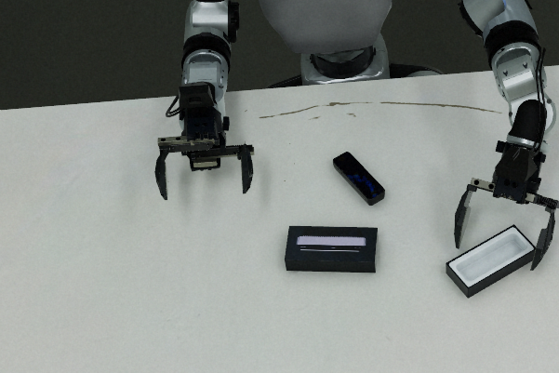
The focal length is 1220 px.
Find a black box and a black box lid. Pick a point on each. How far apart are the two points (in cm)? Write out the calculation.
Black box: at (509, 247), depth ~ 151.2 cm
Black box lid: at (352, 246), depth ~ 150.3 cm
Offset in the image plane ~ 19.3 cm
Depth offset = 151.2 - 150.3 = 0.9 cm
Total distance = sqrt(offset in the image plane**2 + depth offset**2) = sqrt(19.3**2 + 0.9**2) = 19.3 cm
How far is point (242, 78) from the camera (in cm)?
284.5
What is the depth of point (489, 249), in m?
1.501
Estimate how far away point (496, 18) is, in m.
1.515
